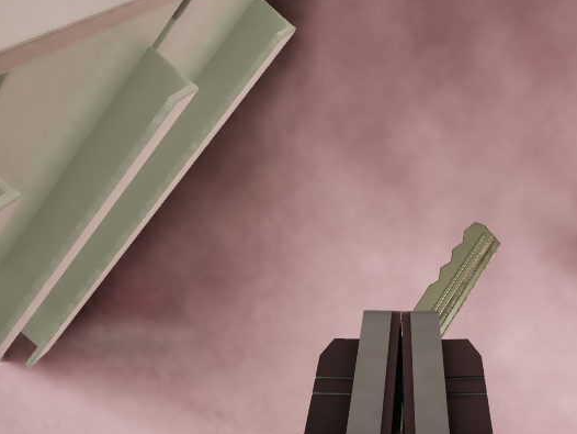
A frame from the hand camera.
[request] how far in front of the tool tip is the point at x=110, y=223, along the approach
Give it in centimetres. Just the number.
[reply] 13.1
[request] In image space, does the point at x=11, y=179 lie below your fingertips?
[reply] no
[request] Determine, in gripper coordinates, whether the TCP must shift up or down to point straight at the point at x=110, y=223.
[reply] down
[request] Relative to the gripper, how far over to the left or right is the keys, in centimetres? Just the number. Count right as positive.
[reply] +1.4
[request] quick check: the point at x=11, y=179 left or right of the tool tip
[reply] left
